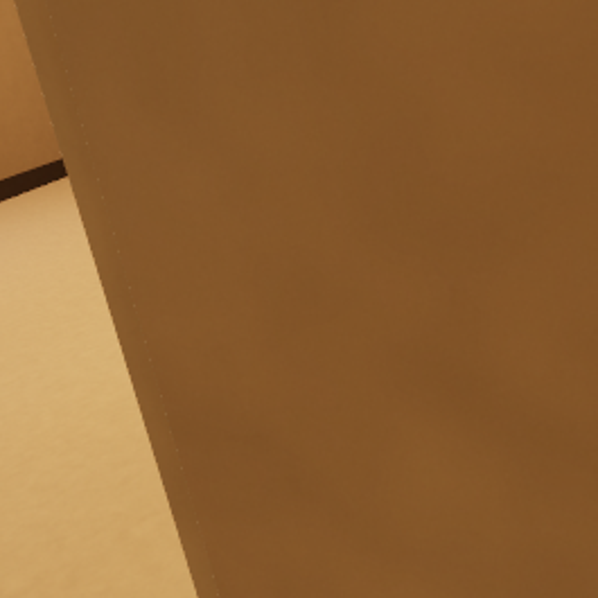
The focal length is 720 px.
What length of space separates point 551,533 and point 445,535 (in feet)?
0.067

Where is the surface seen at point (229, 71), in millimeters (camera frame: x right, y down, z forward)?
(-10, -36, 114)

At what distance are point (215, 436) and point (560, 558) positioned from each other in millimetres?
71

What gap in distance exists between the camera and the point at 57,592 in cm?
103.6

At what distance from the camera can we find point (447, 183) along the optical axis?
0.107 m

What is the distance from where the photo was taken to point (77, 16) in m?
0.121

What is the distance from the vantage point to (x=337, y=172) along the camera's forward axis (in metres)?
0.114

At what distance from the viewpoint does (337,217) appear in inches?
4.60

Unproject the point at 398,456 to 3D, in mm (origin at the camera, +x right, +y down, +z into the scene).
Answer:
(19, 29, 132)

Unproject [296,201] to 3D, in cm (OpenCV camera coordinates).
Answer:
(0.0, -1.6, 11.9)

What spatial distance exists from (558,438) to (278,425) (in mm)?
53

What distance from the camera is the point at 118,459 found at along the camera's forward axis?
52.22 inches

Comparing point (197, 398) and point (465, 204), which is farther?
point (197, 398)

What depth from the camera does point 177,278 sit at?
13.5cm

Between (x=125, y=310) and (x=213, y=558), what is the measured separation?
61 millimetres

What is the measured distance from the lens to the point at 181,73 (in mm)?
118

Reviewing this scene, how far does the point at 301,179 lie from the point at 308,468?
59 millimetres

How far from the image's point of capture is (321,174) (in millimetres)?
115
